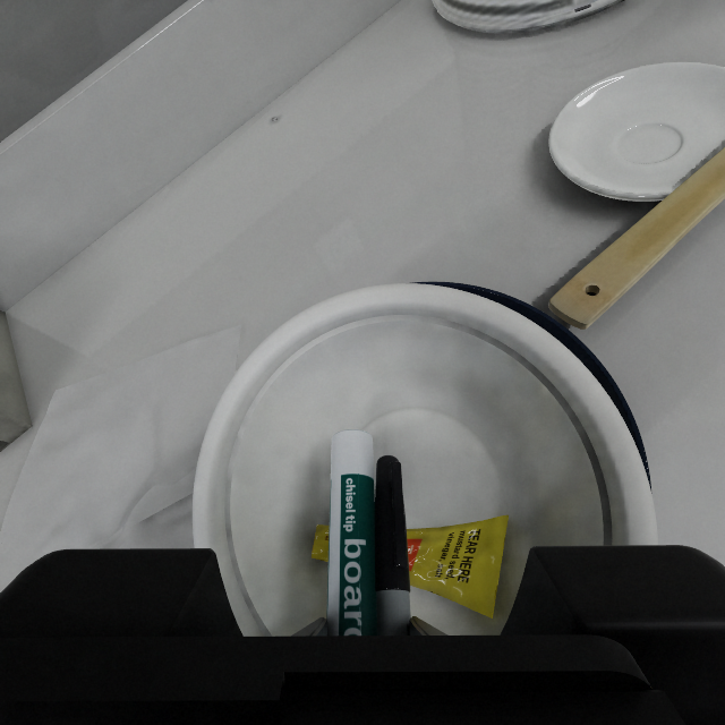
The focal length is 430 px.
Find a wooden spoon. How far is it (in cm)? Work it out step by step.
Pixel: (640, 246)
Endpoints: (634, 225), (663, 257)
Apparent span = √((663 − 634)² + (257 − 225)²) = 43 px
True span ≈ 2.4 cm
Distance from the camera = focal length × true span ÷ apparent span = 430 × 2.4 ÷ 43 = 24.0 cm
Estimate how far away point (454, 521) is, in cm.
18.0
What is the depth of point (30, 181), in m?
0.38
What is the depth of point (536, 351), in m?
0.13
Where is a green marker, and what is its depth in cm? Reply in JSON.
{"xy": [351, 611], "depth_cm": 13.4}
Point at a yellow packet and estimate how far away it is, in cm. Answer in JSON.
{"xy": [457, 549], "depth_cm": 17.4}
